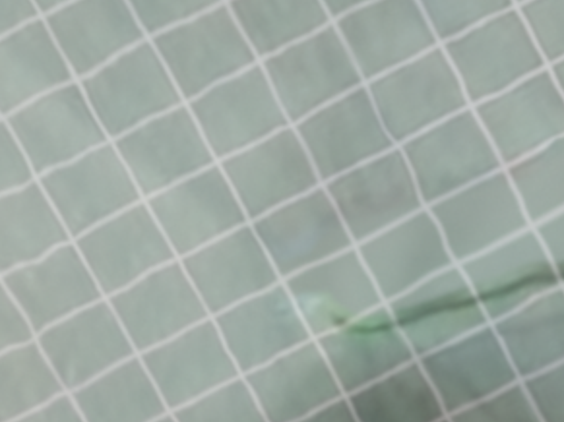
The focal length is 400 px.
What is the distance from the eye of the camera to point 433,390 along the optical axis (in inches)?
9.36

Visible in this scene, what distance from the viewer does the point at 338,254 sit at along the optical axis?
0.766ft

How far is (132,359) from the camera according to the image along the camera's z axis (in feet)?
0.884

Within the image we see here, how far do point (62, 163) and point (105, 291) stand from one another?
78mm

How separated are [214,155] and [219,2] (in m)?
0.087

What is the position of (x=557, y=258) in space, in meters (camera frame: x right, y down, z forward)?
(0.162, 0.027, 0.210)

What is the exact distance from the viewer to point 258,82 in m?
0.226

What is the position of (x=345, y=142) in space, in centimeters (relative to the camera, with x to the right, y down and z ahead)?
(4.0, -4.1, 22.3)

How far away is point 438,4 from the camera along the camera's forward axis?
0.650 ft

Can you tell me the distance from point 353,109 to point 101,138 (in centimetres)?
14.5

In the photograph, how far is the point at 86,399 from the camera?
279 mm

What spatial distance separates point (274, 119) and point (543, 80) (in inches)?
6.11

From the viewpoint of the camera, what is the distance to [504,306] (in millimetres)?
221

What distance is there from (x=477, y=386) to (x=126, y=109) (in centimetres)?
25.9

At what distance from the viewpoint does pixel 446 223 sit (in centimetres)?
21.8

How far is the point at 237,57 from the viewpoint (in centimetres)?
22.5

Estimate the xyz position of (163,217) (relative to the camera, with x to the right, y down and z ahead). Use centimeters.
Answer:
(-6.2, 0.0, 25.0)
